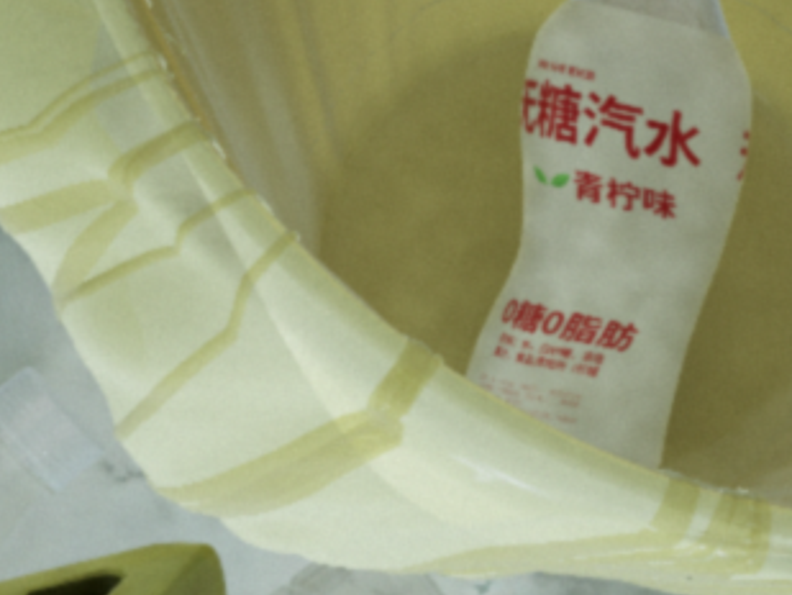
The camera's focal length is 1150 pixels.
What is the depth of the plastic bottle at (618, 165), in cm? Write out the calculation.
Actual size ≈ 7.4 cm
Opposite edges: (523, 147), (740, 189)
Apparent size = √((740 − 523)² + (189 − 147)²) = 221 px
Depth = focal length × actual size / apparent size = 1150 × 7.4 / 221 = 38.5 cm
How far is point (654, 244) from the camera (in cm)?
37.2
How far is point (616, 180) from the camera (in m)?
0.370
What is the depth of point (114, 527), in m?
0.410
